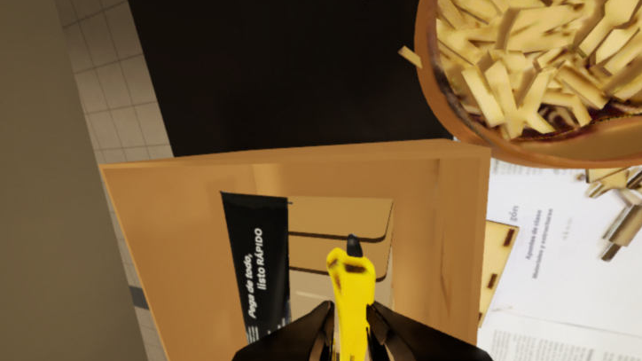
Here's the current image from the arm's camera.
Query: Calculate the tool-frame translation, excluding approach, that aligns the gripper with the wooden offcut at x=631, y=231.
A. 7 inches to the left, 2 inches down
B. 7 inches to the left, 2 inches up
C. 7 inches to the right, 2 inches down
D. 7 inches to the right, 2 inches up
Result: D.
